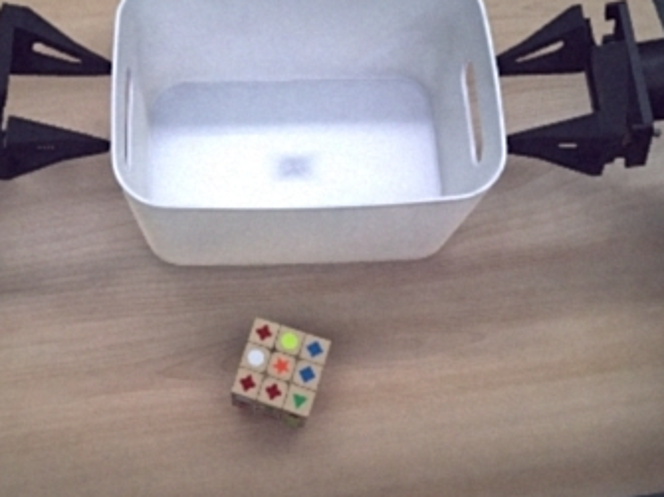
In terms of depth, which comes first from the camera: the white plastic bin located at (x=381, y=139) or the wooden puzzle cube located at (x=274, y=375)?
the wooden puzzle cube
What's the camera depth reading for the surface at (x=389, y=432)?
roughly 66.7 centimetres
At what distance from the camera does the surface at (x=383, y=252) appear?
roughly 67.5 centimetres
